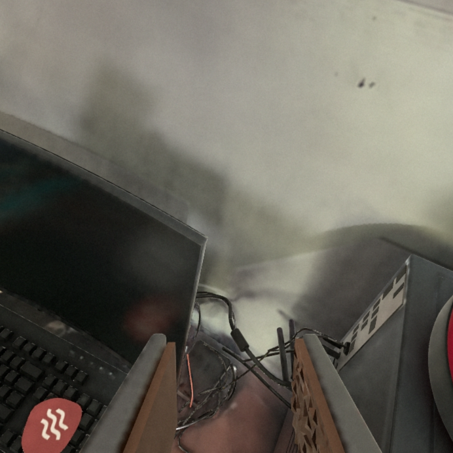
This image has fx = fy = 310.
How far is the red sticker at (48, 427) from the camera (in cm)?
46.2
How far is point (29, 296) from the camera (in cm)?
50.5
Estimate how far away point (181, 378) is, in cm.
52.1
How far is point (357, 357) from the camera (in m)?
0.282
